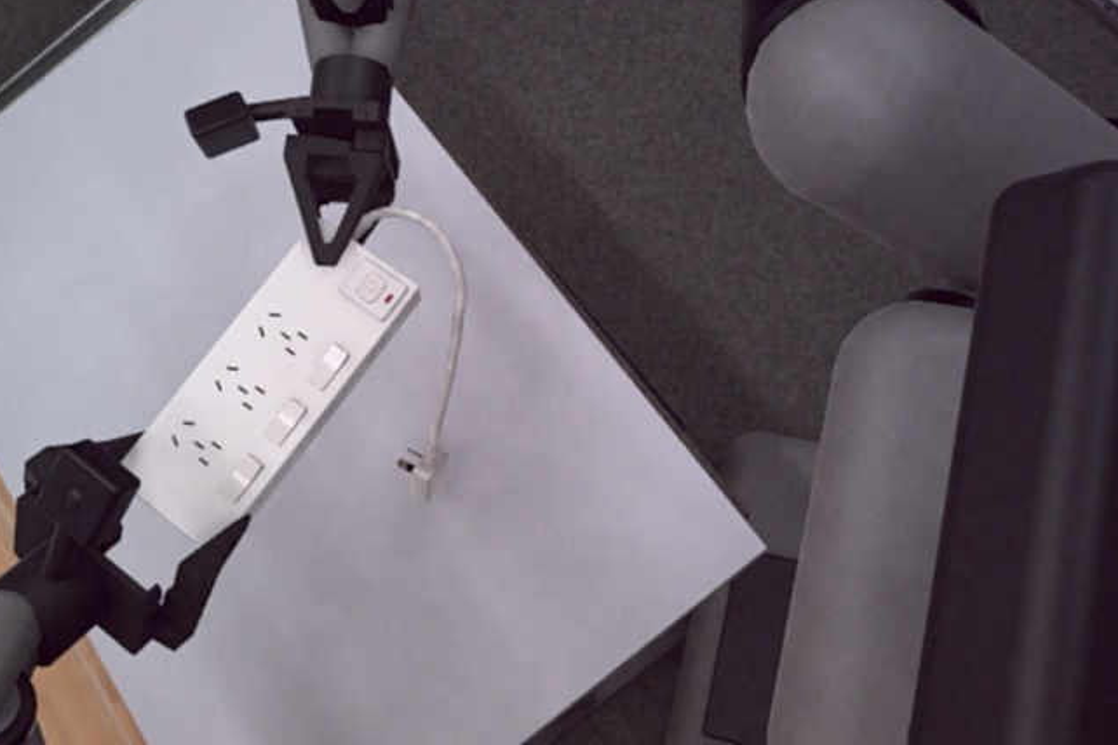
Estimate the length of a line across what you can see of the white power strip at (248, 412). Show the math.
True span ≈ 21.3 cm
Edge pixels: (164, 518), (374, 256)
Span in pixels = √((374 - 164)² + (518 - 256)²) = 336 px
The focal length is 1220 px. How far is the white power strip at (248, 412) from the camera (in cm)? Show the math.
Depth = focal length · true span / span in pixels = 1220 · 21.3 / 336 = 77.3 cm
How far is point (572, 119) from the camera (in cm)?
175.1
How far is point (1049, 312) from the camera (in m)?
0.300
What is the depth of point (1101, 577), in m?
0.278
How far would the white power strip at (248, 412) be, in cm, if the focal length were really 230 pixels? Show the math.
Depth = focal length · true span / span in pixels = 230 · 21.3 / 336 = 14.6 cm
